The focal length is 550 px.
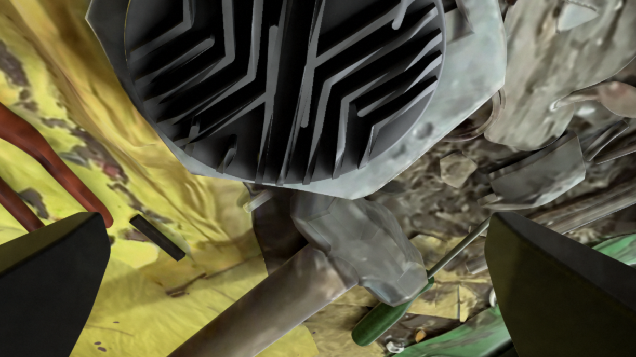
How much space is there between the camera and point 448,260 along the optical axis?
0.390m

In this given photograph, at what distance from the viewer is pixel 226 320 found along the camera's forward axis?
0.352m

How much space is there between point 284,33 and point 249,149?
61 millimetres

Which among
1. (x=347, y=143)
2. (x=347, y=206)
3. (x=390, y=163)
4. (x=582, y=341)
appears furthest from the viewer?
(x=347, y=206)

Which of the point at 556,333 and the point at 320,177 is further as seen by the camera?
the point at 320,177

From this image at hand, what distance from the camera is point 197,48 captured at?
7.65 inches

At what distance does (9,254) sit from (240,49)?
0.138 meters

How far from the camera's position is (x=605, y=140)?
0.315 metres

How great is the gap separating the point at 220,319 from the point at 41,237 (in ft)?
0.915

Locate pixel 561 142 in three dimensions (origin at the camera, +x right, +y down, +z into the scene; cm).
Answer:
(14.1, -2.1, 31.6)

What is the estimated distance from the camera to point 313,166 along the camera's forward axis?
0.238m

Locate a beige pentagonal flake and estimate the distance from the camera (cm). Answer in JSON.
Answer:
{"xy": [451, 168], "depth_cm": 34.4}

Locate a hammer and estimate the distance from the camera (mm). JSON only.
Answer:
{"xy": [322, 272], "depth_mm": 348}

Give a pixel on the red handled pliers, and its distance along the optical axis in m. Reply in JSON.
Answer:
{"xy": [61, 172], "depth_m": 0.332}

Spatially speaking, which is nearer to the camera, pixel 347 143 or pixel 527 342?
pixel 527 342

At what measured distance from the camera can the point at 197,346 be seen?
1.147 ft

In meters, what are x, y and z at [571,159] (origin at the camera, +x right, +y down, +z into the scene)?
(0.149, -0.011, 0.322)

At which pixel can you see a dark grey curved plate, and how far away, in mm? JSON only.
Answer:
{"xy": [526, 189], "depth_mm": 342}

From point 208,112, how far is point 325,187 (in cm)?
8.3

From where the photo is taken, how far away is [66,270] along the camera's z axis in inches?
3.58

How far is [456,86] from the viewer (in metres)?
0.248
